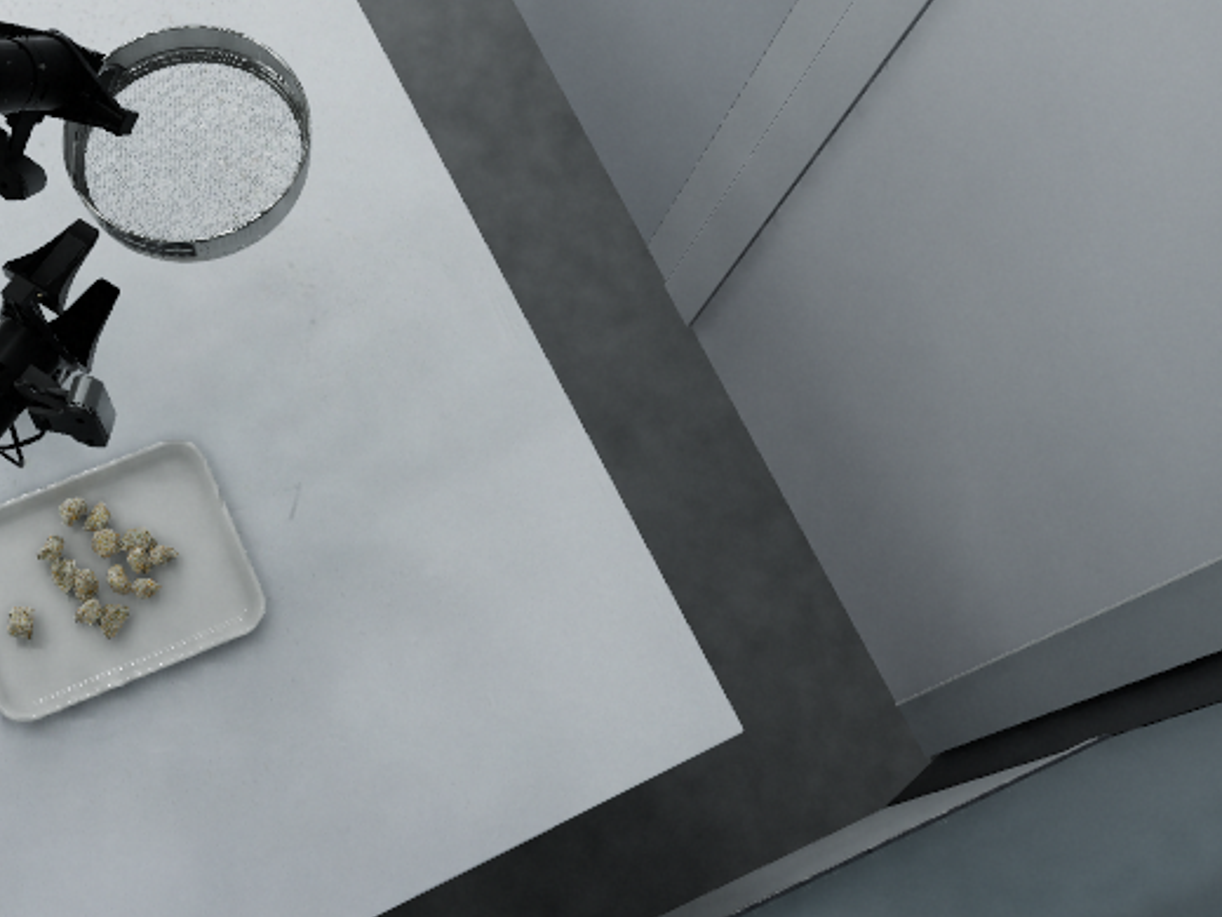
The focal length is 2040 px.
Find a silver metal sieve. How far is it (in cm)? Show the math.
Location: (219, 38)
Opposite edges: (61, 144), (312, 144)
Apparent size = 312 - 61 = 251 px
True size ≈ 20.7 cm
Distance from the camera = focal length · true size / apparent size = 2040 · 20.7 / 251 = 168.2 cm
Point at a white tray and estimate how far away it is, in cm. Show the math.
Location: (210, 600)
Opposite edges: (61, 479), (140, 676)
Apparent size = √((140 - 61)² + (676 - 479)²) = 212 px
True size ≈ 19.3 cm
Distance from the camera = focal length · true size / apparent size = 2040 · 19.3 / 212 = 185.7 cm
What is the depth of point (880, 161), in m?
2.112
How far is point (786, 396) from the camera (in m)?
2.576
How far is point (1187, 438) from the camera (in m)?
1.810
